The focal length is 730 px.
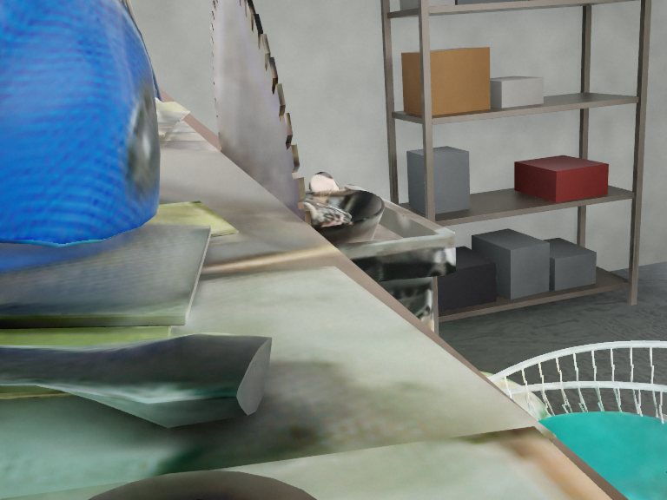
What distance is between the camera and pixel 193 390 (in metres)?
0.08

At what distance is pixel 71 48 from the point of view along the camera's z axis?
0.13 m

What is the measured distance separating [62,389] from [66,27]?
0.07 m

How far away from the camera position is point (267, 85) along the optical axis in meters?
0.22

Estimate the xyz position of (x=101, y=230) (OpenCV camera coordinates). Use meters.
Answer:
(-0.046, -0.004, 0.143)

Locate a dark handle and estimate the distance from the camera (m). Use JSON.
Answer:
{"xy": [176, 365], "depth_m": 0.080}

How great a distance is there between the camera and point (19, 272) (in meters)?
0.13

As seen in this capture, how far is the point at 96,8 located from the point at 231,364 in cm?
8.3

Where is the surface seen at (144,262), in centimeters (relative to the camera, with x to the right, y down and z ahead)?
(-3.6, 0.2, 13.9)

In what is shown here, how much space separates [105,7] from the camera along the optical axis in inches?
5.27

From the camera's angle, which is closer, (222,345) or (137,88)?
(222,345)

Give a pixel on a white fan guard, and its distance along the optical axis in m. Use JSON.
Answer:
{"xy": [630, 385], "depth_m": 0.639}

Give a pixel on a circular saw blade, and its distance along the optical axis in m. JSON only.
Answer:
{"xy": [255, 124], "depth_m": 0.247}

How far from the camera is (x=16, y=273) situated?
13.1 cm

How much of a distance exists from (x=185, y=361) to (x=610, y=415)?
0.61 meters

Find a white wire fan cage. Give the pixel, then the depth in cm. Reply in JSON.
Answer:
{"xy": [511, 369], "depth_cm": 61.7}

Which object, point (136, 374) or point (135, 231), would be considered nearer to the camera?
point (136, 374)

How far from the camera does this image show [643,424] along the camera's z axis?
614mm

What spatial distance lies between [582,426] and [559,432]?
2.5 centimetres

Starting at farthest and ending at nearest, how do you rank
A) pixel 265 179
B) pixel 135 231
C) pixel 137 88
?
pixel 265 179, pixel 135 231, pixel 137 88

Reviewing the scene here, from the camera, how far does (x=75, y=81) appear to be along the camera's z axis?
0.13 m
